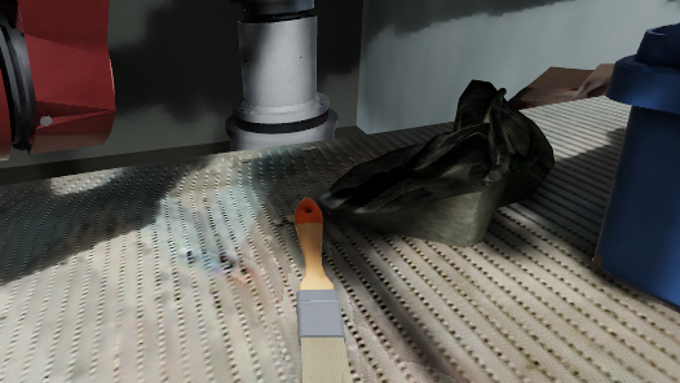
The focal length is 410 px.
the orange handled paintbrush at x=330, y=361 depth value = 18.7 centimeters
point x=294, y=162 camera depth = 41.5 centimeters
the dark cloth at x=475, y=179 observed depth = 28.2 centimeters
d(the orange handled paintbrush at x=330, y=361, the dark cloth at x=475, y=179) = 15.3 centimeters
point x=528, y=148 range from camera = 36.9 centimeters
